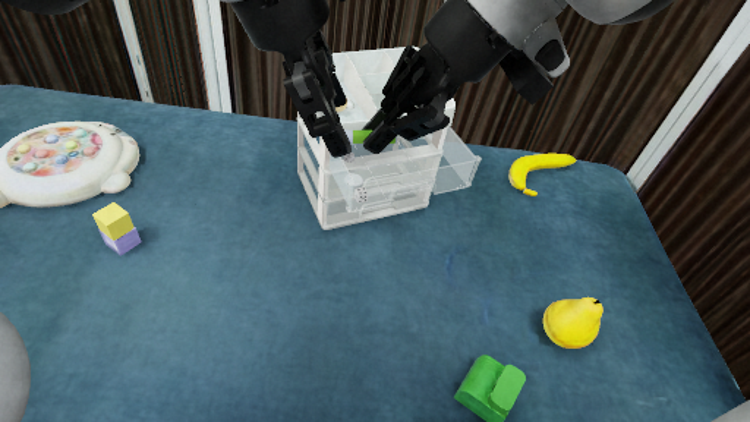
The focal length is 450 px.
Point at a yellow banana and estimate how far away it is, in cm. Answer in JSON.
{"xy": [554, 160], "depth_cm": 95.0}
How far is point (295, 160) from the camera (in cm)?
89.2
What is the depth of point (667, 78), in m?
0.85
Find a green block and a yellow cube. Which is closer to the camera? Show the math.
Green block: pixel (492, 386), depth ~ 57.1 cm
Yellow cube: pixel (122, 224), depth ~ 66.0 cm
Depths: 57.1 < 66.0
Closer: green block
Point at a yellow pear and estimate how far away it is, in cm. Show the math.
Position in the image: (569, 323)
Edges: (573, 298), (573, 348)
Size in pixels = 348 - 298 = 50 px
True size ~ 7.1 cm
Distance from the camera = focal length * true size / size in pixels = 450 * 7.1 / 50 = 63.9 cm
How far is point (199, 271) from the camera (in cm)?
68.4
